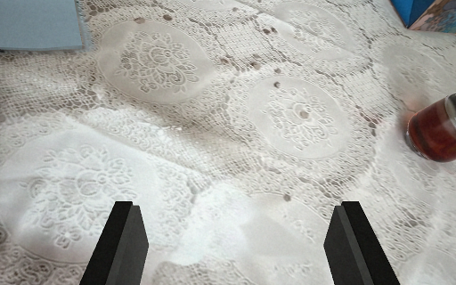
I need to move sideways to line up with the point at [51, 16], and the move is 160 millimeters left.
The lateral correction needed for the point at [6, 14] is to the left.
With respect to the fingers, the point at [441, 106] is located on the right.
